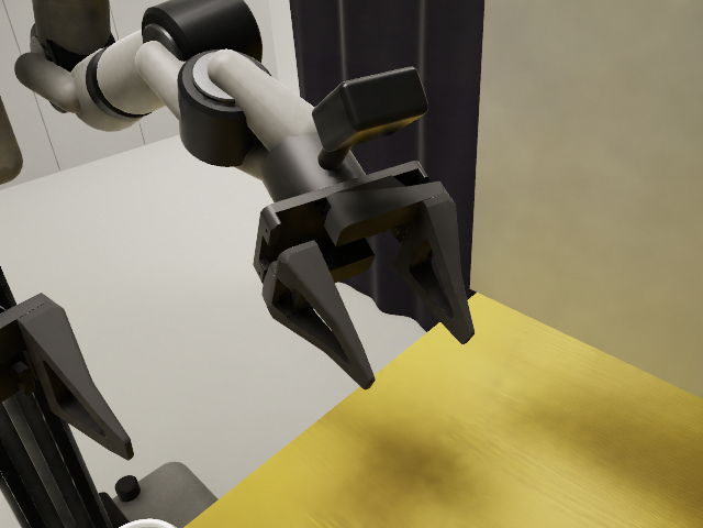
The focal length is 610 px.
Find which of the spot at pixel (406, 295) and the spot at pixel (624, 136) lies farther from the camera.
the spot at pixel (406, 295)

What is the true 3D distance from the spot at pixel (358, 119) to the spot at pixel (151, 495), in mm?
1054mm

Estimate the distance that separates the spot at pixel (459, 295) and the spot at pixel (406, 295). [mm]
1484mm

